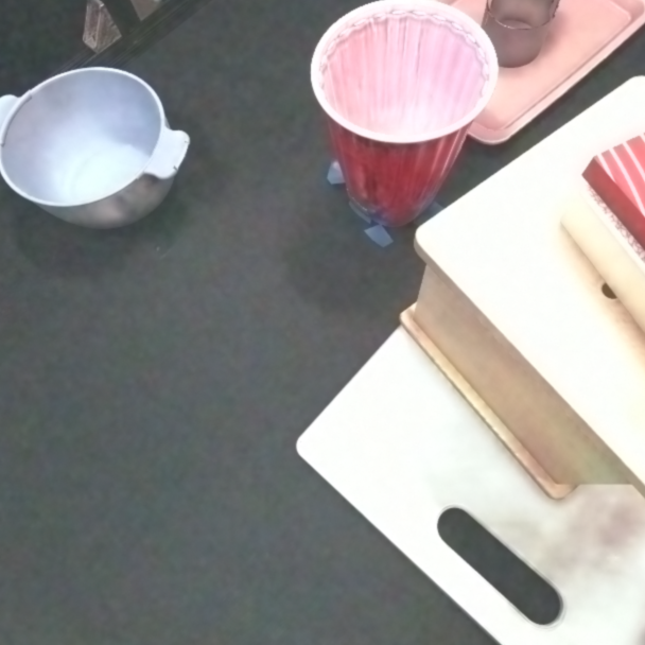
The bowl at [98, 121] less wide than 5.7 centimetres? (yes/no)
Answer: no
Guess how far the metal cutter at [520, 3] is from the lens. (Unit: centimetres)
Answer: Approximately 36.6 centimetres.
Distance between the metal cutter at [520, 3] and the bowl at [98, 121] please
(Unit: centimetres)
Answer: They're about 36.6 centimetres apart.
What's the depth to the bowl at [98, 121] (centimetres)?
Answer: About 35.1 centimetres from the camera.
